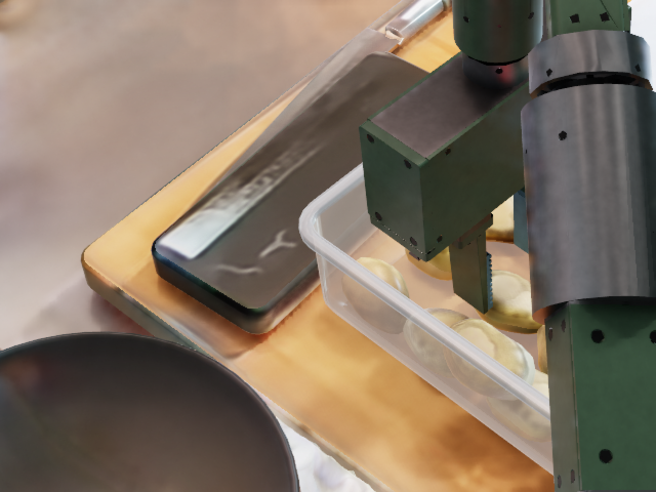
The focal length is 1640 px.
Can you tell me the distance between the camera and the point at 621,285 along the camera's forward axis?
2.086 feet

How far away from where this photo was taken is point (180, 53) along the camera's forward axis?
1.20 m

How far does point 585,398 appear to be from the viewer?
0.63 metres

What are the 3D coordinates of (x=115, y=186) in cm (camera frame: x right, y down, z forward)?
(-14.5, -4.1, 111.6)

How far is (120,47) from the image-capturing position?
1211 mm

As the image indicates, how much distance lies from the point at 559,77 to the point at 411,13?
0.47 metres

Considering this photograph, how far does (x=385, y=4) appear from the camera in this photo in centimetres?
121.9

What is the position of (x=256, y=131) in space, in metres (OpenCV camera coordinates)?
(-0.047, -0.075, 1.084)

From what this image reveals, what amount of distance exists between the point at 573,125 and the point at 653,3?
504 millimetres

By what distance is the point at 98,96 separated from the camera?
1.18 m

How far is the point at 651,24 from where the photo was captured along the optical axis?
3.660 feet

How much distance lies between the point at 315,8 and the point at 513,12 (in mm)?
468

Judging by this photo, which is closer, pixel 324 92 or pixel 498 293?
pixel 498 293

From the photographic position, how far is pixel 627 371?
636mm

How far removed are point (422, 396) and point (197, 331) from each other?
14.4 centimetres

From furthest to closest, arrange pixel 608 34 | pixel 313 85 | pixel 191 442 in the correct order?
pixel 313 85, pixel 191 442, pixel 608 34

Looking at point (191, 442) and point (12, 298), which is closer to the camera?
point (191, 442)

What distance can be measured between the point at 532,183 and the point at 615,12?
0.261ft

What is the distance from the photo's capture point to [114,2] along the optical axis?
4.091ft

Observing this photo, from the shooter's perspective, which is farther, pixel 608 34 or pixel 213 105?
pixel 213 105

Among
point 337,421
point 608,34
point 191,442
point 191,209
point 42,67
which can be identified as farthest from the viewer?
point 42,67

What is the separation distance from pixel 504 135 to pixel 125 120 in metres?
0.41

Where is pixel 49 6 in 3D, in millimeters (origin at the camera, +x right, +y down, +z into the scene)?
(-212, -182, 1250)
